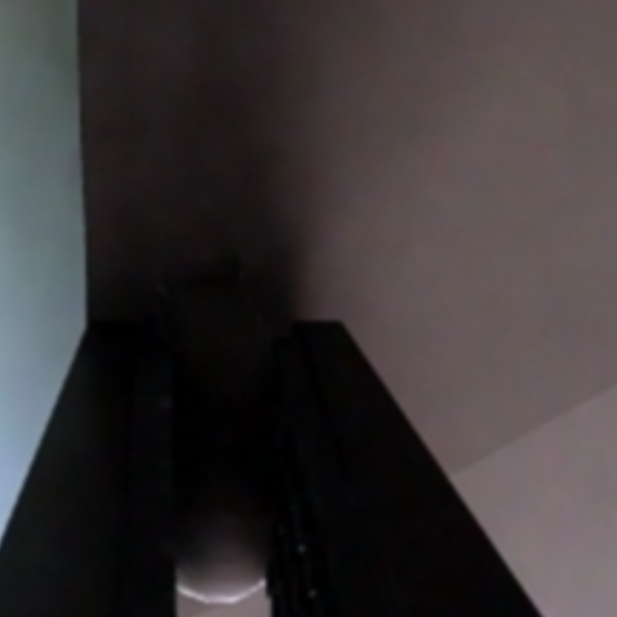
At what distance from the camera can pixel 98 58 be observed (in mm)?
67

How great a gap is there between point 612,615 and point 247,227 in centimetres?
15.8

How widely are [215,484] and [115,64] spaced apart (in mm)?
37

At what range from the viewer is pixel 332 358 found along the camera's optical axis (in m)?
0.072

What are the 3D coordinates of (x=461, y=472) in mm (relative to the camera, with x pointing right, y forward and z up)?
(20, 125, -22)

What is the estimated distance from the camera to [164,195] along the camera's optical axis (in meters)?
0.072

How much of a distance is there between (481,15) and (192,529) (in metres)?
0.061

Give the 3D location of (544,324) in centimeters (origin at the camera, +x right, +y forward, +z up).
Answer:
(3.2, 12.5, -0.1)

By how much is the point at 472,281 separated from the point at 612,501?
0.080 m

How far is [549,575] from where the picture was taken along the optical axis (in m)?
0.167

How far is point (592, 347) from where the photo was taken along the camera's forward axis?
137 mm

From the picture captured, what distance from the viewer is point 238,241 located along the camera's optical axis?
77mm

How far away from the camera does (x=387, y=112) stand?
8.6 centimetres

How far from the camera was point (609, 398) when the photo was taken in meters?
0.148

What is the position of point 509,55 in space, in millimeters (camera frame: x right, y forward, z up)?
(23, 97, 29)

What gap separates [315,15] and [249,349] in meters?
0.032

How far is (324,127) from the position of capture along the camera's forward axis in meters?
0.081

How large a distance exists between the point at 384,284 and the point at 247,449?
1.31 inches
